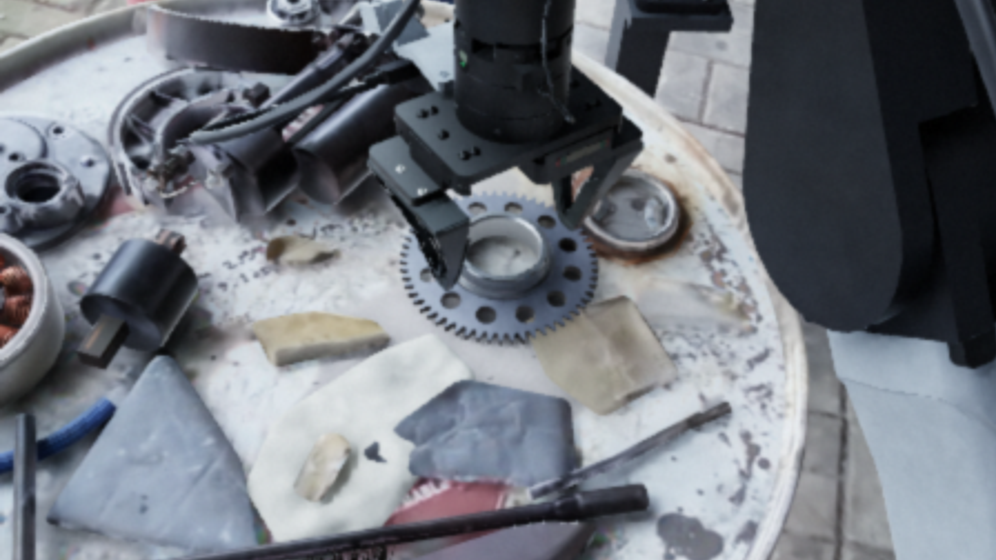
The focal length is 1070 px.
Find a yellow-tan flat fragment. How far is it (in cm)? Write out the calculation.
Location: (310, 327)
Edge pixels: (260, 345), (375, 322)
Size in pixels = sqrt((375 - 260)**2 + (345 - 322)**2) = 117 px
True size ~ 6.4 cm
Depth = focal length * true size / size in pixels = 1070 * 6.4 / 117 = 58.5 cm
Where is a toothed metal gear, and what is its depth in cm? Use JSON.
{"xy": [479, 292], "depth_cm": 62.4}
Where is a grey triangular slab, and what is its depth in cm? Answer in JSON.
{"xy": [158, 436], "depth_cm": 54.9}
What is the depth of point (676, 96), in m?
2.137
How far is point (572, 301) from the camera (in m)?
0.633
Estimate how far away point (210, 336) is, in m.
0.594
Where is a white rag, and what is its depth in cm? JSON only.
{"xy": [383, 485], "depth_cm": 54.7}
